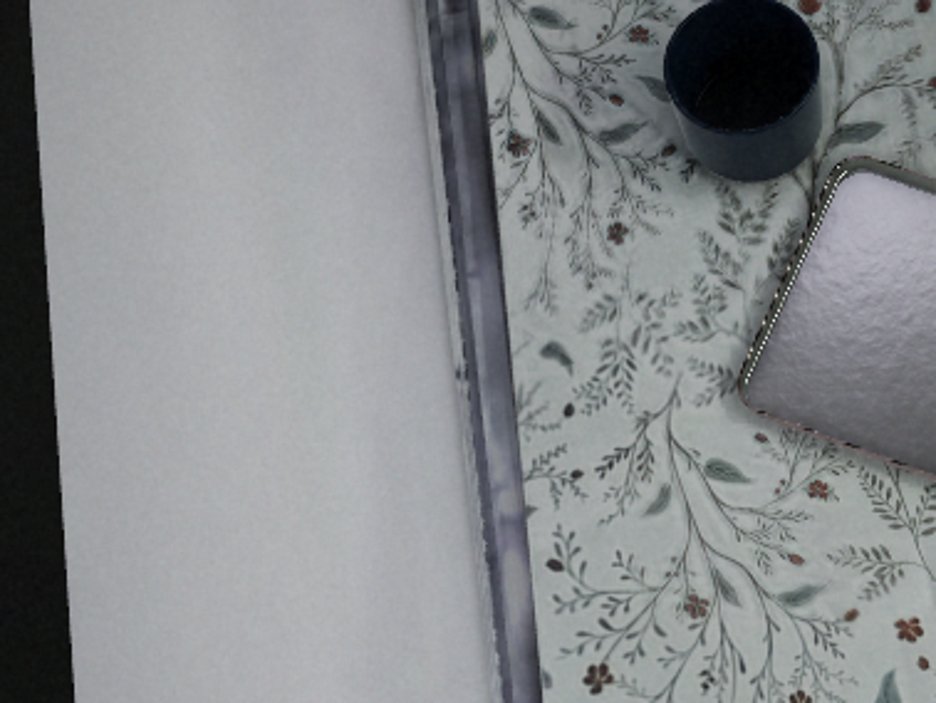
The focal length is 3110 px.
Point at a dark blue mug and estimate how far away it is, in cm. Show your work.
Pixel: (744, 75)
Edge pixels: (666, 91), (822, 91)
Span in the image = 822 − 666 = 156 px
Real span ≈ 9.7 cm
Distance = focal length × real span ÷ span in the image = 3110 × 9.7 ÷ 156 = 193.4 cm
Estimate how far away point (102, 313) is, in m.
1.06
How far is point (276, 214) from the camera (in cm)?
143.0
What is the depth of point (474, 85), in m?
2.07
